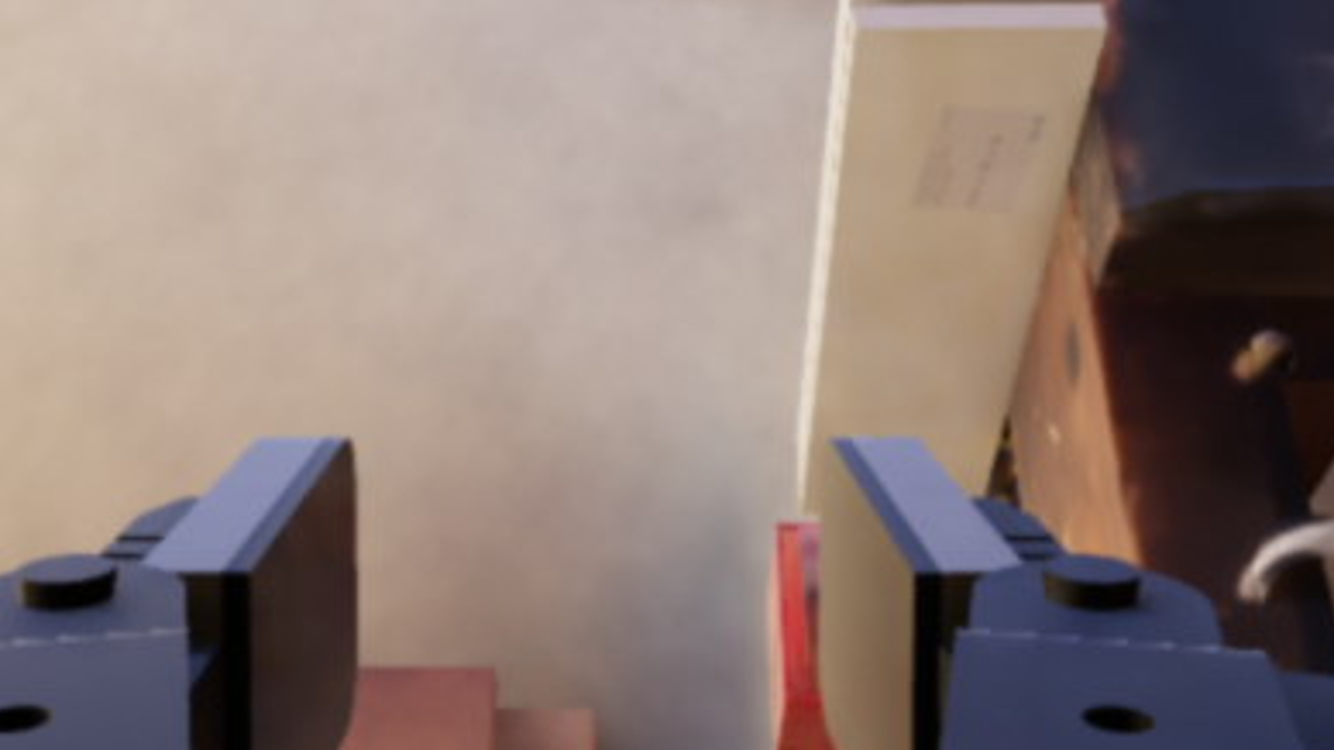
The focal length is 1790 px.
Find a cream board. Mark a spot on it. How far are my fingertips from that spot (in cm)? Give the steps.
Where the fingertips would meet: pixel (586, 590), depth ≈ 13.2 cm
Cream board: pixel (923, 290), depth ≈ 95.3 cm
Forward = object depth - fingertip depth = 95.3 - 13.2 = 82.1 cm
Right of the fingertips ≈ 17.1 cm
Down from the fingertips ≈ 5.1 cm
Straight-line distance = sqrt(forward^2 + right^2 + down^2) = sqrt(82.1^2 + 17.1^2 + 5.1^2) = 84.0 cm
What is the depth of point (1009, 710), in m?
0.064
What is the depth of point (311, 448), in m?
0.129
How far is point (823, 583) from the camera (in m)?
0.136
